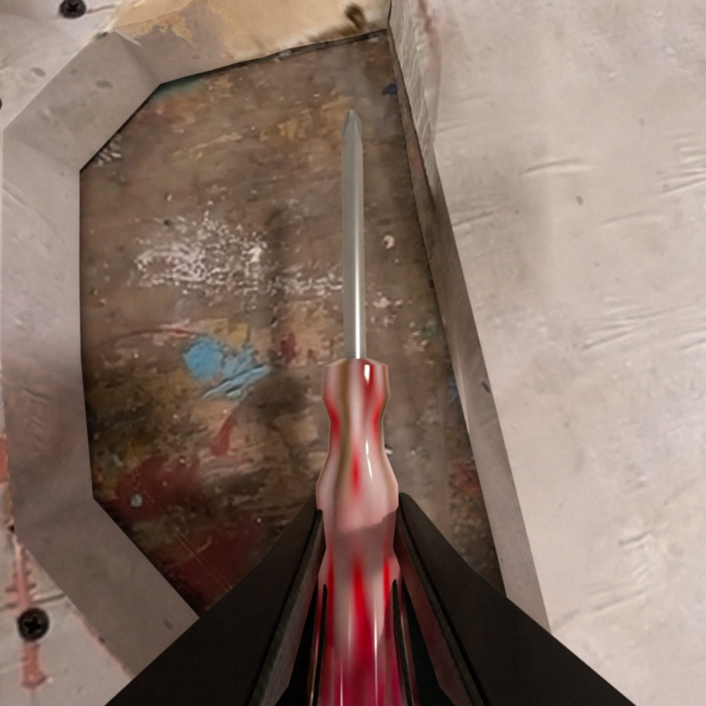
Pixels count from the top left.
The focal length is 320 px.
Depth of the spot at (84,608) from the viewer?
89 millimeters

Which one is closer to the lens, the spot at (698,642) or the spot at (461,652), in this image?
the spot at (461,652)

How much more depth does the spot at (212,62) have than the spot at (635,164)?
30 millimeters

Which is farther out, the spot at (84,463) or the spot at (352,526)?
the spot at (84,463)

